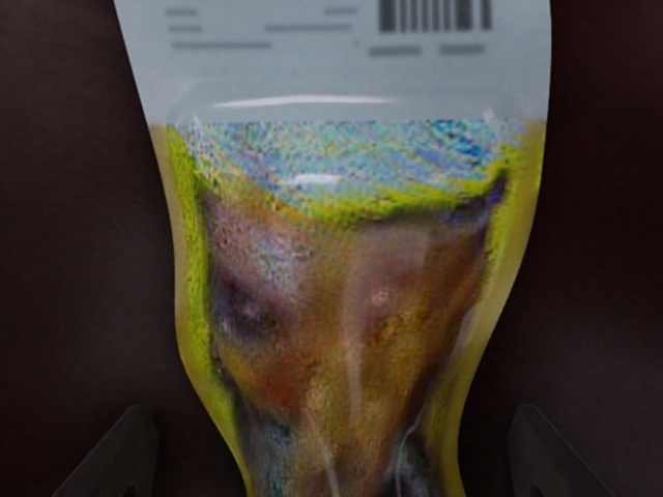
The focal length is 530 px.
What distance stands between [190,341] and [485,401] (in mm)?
68

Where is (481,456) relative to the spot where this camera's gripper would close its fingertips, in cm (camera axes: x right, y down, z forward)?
(3.5, 1.1, 0.7)

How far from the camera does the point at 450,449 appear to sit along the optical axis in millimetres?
114

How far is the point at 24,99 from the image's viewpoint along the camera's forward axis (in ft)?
0.364

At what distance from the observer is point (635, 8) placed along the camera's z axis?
107mm

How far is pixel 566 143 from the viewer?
0.111 m

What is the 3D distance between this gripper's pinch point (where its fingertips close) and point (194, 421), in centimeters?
3.3

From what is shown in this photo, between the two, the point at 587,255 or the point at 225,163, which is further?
the point at 587,255

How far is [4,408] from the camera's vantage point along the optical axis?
0.124 metres

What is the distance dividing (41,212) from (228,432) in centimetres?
6.3

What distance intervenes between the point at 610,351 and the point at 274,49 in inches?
3.81

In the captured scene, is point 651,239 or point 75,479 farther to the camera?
point 651,239

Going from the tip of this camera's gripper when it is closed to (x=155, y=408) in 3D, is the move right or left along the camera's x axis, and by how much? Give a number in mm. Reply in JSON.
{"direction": "left", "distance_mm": 41}

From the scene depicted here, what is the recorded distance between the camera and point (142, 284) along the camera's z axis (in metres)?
0.118

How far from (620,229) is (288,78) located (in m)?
0.077

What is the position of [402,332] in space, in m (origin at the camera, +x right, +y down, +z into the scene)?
(0.014, 0.016, 0.104)

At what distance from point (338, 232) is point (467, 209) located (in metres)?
0.025

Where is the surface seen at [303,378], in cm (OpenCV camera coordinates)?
(-0.5, 2.5, 10.2)

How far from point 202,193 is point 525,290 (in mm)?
72

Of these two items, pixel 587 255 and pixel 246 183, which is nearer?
pixel 246 183

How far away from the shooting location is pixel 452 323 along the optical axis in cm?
11.2

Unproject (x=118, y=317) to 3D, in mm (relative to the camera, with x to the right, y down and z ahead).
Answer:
(-48, 15, 119)

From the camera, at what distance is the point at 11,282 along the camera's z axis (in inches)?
4.65

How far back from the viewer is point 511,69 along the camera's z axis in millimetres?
98
